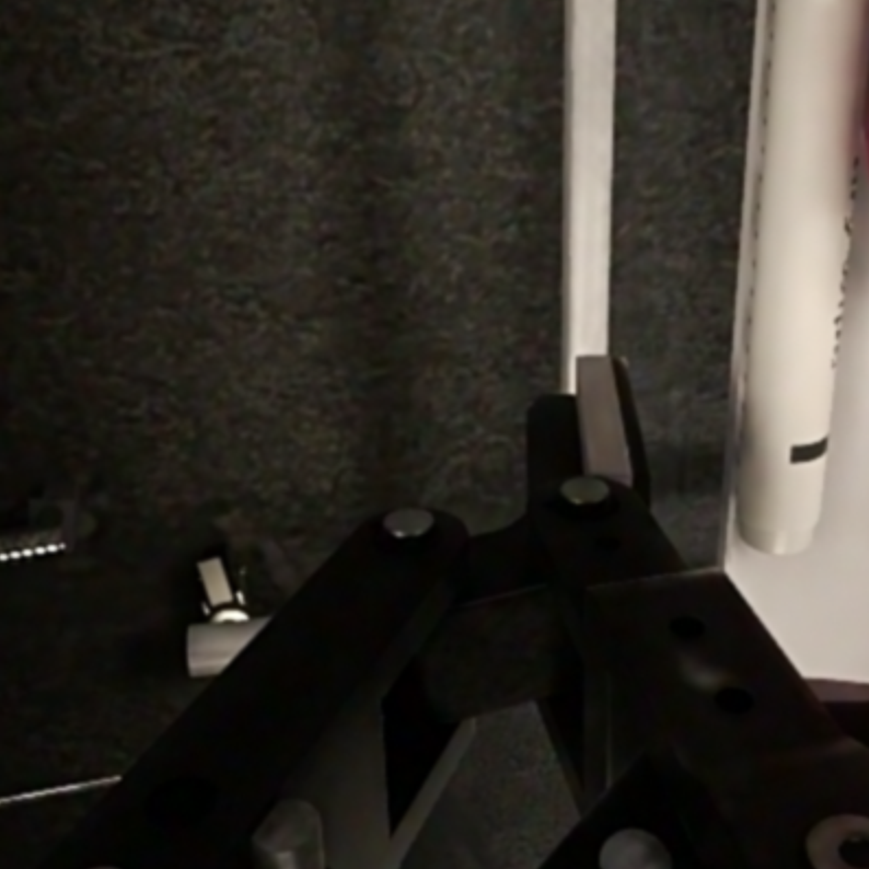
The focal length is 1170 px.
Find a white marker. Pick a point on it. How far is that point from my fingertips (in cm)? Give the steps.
Where the fingertips would meet: at (757, 407), depth ~ 17.1 cm
White marker: at (806, 233), depth ~ 18.6 cm
Ahead = object depth - fingertip depth = 18.6 - 17.1 = 1.5 cm
Right of the fingertips ~ 1.1 cm
Down from the fingertips ~ -2.7 cm
Distance = sqrt(ahead**2 + right**2 + down**2) = sqrt(1.5**2 + 1.1**2 + (-2.7)**2) = 3.3 cm
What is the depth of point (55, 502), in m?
0.831
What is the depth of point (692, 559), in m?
1.036
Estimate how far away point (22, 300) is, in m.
0.839
